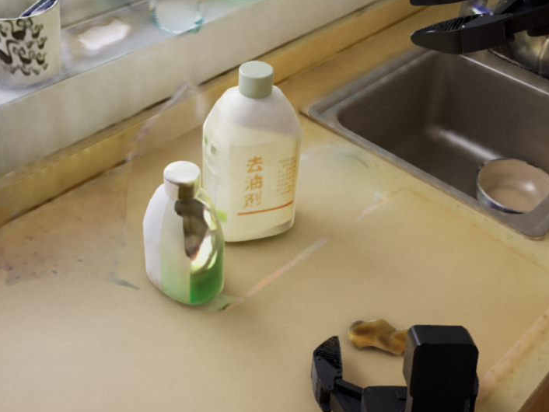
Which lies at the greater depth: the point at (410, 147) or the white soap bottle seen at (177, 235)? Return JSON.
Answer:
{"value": "point at (410, 147)"}
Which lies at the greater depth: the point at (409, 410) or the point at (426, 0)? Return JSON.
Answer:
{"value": "point at (426, 0)"}
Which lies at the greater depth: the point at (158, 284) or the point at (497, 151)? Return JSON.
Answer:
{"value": "point at (497, 151)"}
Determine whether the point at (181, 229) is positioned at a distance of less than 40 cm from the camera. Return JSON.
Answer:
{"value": false}
